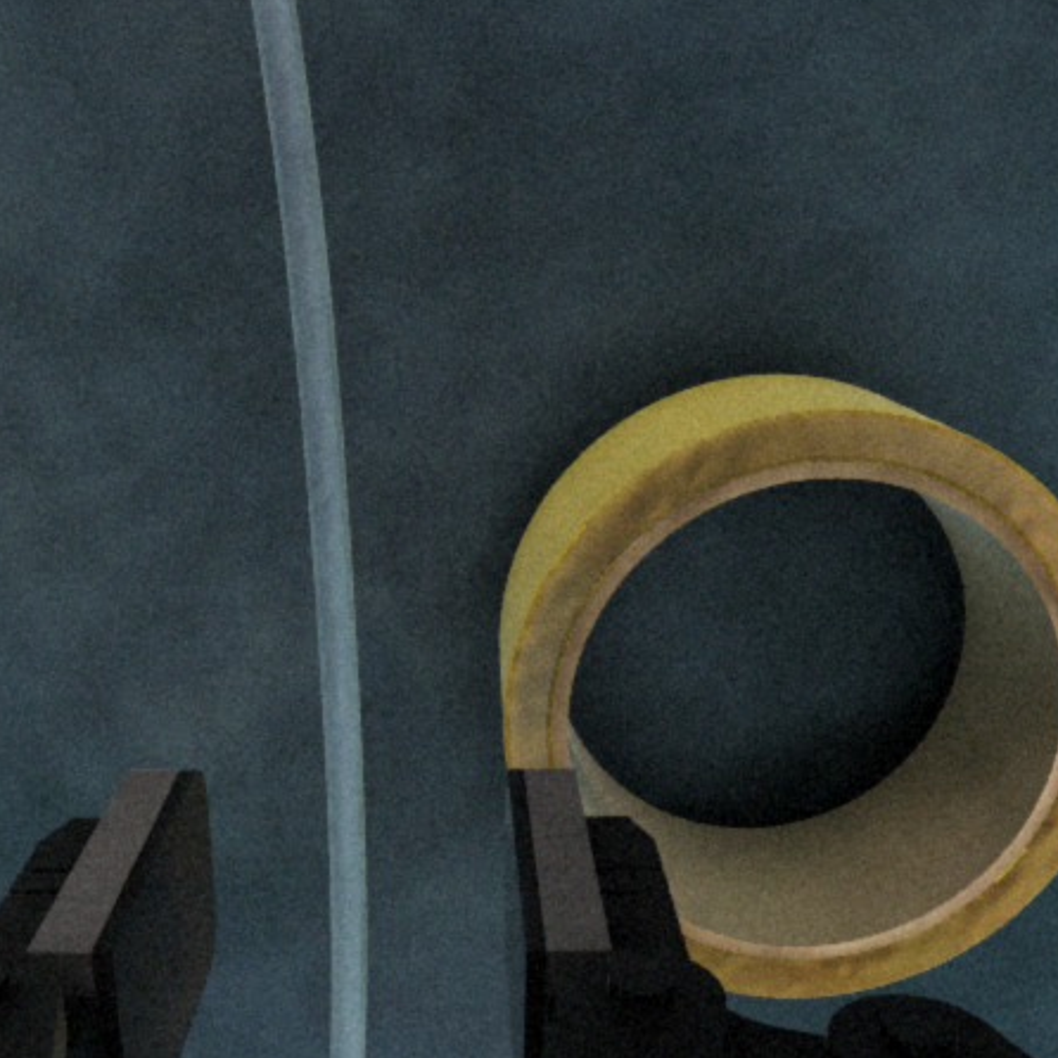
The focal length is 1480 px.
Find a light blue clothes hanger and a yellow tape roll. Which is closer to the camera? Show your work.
Light blue clothes hanger: pixel (345, 800), depth ≈ 17.5 cm
Yellow tape roll: pixel (959, 869), depth ≈ 25.7 cm
Depths: 17.5 < 25.7
Closer to the camera: light blue clothes hanger
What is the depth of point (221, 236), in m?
0.266
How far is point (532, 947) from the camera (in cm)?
11.3
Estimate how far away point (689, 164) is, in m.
0.262
